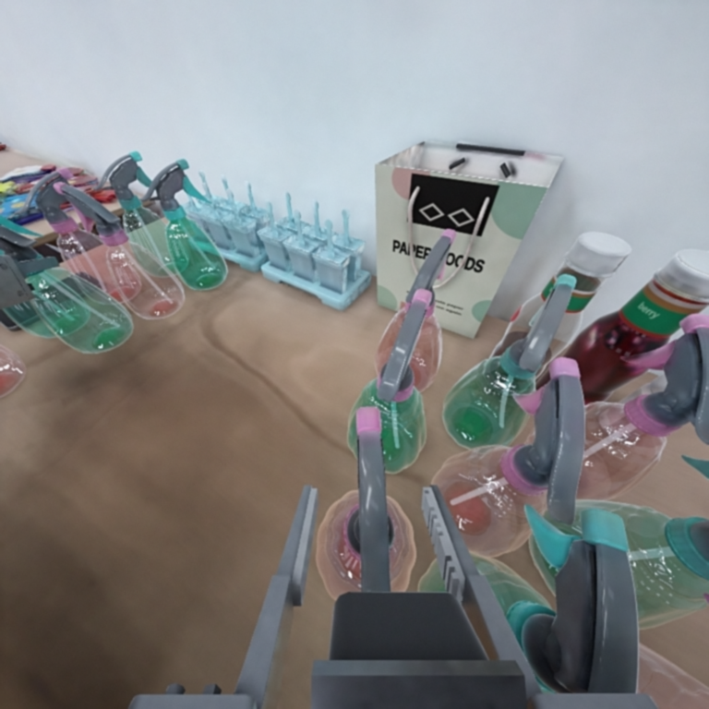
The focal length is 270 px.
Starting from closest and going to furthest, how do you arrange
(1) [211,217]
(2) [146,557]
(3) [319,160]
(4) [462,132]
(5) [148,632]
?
(5) [148,632], (2) [146,557], (4) [462,132], (3) [319,160], (1) [211,217]

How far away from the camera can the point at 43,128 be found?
35.45 inches

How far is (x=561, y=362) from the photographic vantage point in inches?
6.68

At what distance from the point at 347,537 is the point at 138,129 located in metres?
0.967

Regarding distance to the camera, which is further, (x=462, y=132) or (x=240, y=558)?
(x=462, y=132)

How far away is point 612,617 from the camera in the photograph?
101 millimetres

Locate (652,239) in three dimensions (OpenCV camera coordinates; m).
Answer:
(0.341, -0.132, 0.312)

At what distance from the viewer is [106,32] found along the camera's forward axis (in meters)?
0.520

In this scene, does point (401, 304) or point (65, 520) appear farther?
point (401, 304)

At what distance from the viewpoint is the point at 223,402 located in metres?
0.374

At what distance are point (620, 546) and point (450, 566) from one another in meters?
0.076

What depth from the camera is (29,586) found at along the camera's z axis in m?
0.252

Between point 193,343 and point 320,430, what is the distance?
26.5 centimetres

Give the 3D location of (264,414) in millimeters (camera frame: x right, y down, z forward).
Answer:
(-120, 81, 363)

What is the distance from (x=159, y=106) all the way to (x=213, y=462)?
2.418ft

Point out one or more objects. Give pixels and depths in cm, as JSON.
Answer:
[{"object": "green spray bottle", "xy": [199, 270], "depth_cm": 48.9}]

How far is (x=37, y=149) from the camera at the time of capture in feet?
3.386

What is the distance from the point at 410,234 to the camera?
1.139ft
